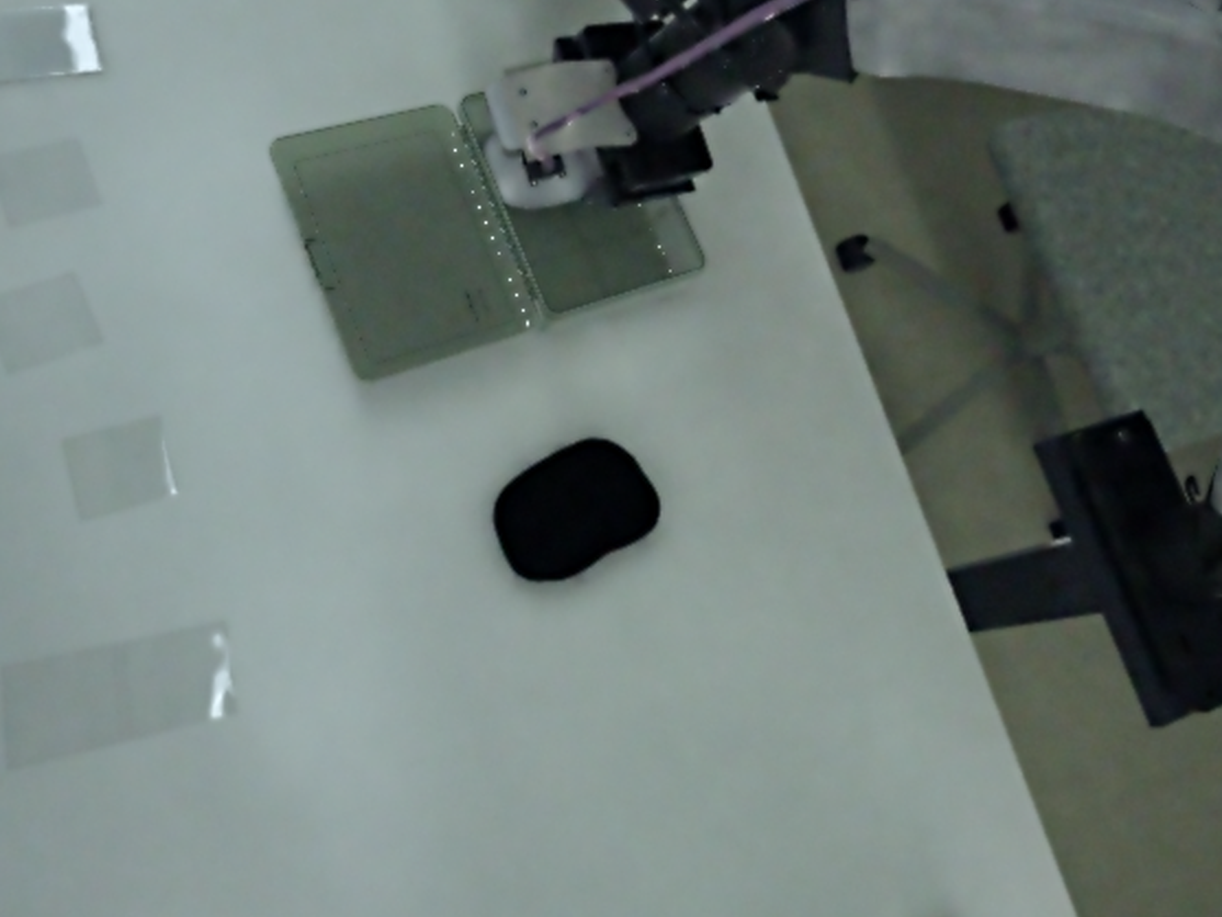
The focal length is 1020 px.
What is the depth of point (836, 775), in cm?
64.1
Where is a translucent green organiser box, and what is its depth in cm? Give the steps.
Location: (404, 222)
Edge pixels: (458, 104), (523, 335)
Size in the image = √((523 − 458)² + (335 − 104)²) = 240 px
Real size ≈ 16.1 cm
Distance from the camera = focal length × real size / size in the image = 1020 × 16.1 / 240 = 68.4 cm
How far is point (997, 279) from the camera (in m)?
1.769
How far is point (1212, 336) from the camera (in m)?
1.225
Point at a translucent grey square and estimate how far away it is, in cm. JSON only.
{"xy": [36, 191], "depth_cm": 61.5}
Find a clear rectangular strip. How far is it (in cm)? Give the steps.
Location: (145, 674)
Edge pixels: (106, 645), (127, 741)
Size in the image = √((127 − 106)² + (741 − 645)²) = 98 px
Real size ≈ 5.1 cm
Distance from the camera = focal length × real size / size in the image = 1020 × 5.1 / 98 = 53.1 cm
